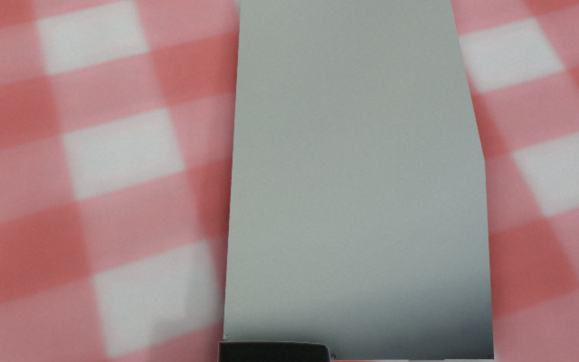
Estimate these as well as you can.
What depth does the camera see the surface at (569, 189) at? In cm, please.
It's about 20.7 centimeters away.

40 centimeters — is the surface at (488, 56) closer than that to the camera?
yes

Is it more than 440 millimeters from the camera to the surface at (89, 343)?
no

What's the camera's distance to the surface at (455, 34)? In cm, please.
Roughly 22.8 centimeters from the viewpoint.

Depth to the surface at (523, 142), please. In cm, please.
It's about 21.4 centimeters away.

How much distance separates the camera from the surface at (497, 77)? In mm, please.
I'd estimate 225 millimeters.

